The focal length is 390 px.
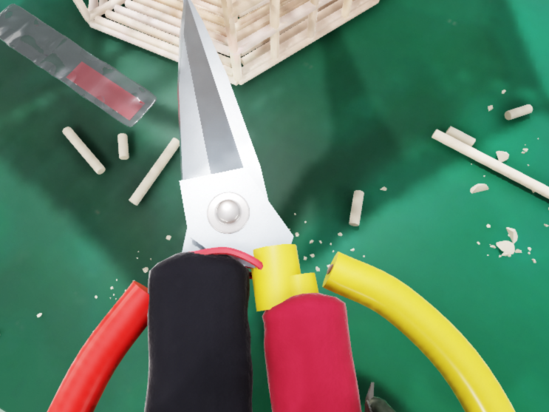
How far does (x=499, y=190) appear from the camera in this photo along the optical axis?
0.598ft

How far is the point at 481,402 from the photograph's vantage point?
88 millimetres

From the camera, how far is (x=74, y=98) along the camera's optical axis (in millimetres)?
198

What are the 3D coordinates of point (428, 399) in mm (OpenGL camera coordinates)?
(61, -76, -155)

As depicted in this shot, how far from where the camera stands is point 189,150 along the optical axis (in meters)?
0.10

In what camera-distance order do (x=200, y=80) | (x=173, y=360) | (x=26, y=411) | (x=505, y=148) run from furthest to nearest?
(x=505, y=148), (x=26, y=411), (x=200, y=80), (x=173, y=360)

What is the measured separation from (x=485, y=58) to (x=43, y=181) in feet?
0.75

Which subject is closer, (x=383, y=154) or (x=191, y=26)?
(x=191, y=26)

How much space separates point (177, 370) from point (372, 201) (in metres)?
0.12

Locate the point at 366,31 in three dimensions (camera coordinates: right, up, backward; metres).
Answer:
(0.049, 0.093, -0.210)

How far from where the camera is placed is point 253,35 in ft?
0.57

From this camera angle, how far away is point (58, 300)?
0.17m

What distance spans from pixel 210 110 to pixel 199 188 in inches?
0.93

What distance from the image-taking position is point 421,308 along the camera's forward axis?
0.305ft

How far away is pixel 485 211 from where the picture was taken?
179 millimetres

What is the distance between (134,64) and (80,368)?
0.17 meters

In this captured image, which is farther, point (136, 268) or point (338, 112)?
point (338, 112)
